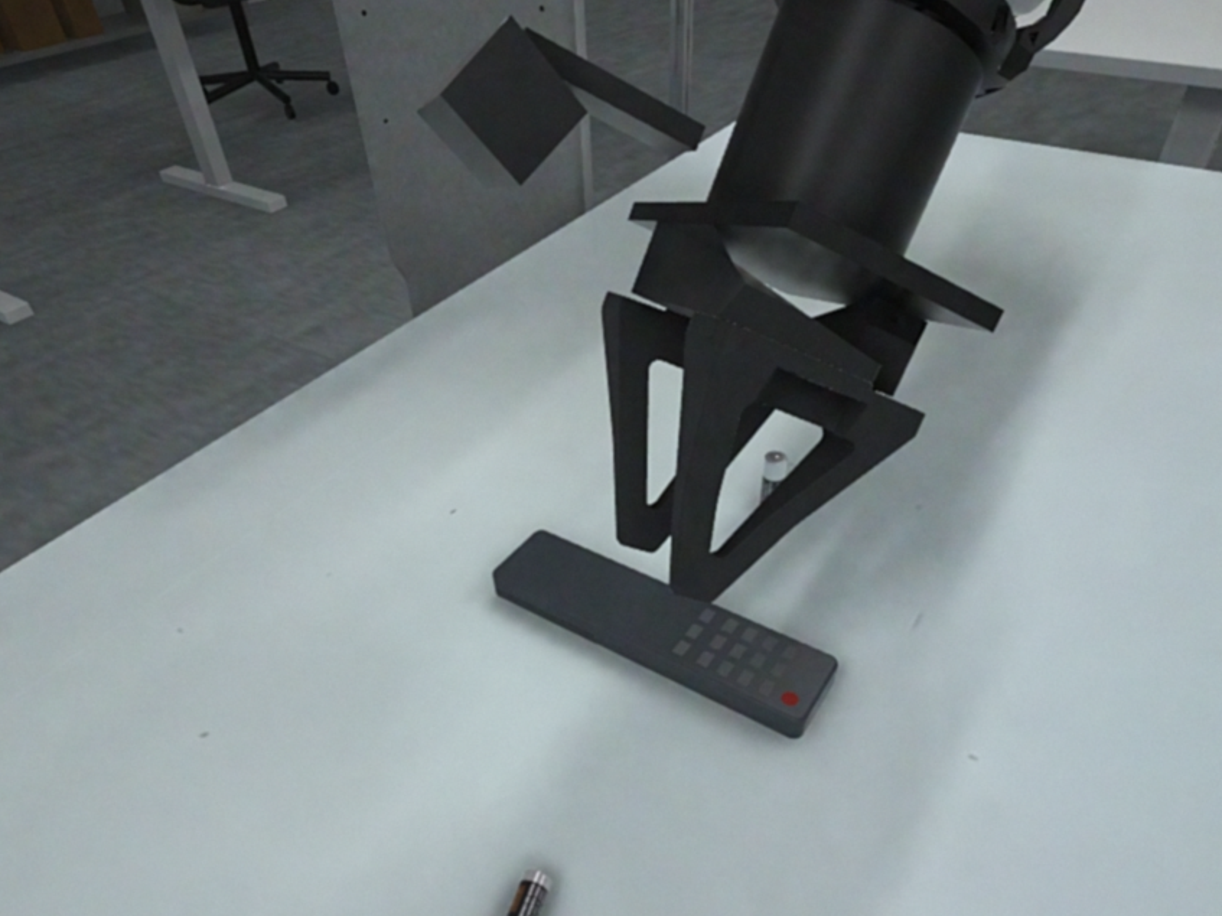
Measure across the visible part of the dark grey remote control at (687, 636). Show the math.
True size: about 15.1 cm
Opposite edges: (513, 552), (822, 702)
Size in pixels = sqrt((822 - 513)^2 + (702 - 552)^2) = 343 px
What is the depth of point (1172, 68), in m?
1.287
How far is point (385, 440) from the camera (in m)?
0.474
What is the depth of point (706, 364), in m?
0.204
